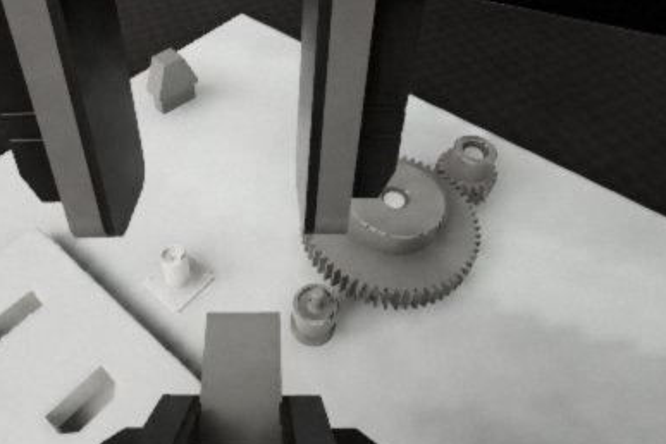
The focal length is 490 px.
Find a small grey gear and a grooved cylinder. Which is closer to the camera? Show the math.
Small grey gear: pixel (482, 183), depth ≈ 18.5 cm
Grooved cylinder: pixel (315, 329), depth ≈ 14.6 cm
Depths: 14.6 < 18.5
Closer to the camera: grooved cylinder
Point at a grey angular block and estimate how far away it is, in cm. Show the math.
Pixel: (166, 81)
Endpoints: (148, 91), (190, 67)
Span in pixels = √((190 - 148)² + (91 - 67)²) = 48 px
Physical span ≈ 2.1 cm
Distance = focal length × physical span / span in pixels = 490 × 2.1 / 48 = 21.4 cm
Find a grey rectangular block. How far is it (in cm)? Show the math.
Pixel: (243, 439)
Endpoints: (199, 391), (281, 394)
Span in pixels = √((281 - 199)² + (394 - 391)²) = 82 px
Physical span ≈ 1.3 cm
Distance = focal length × physical span / span in pixels = 490 × 1.3 / 82 = 7.8 cm
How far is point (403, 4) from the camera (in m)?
0.061
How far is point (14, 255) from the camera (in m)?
0.166
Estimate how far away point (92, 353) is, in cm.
14.4
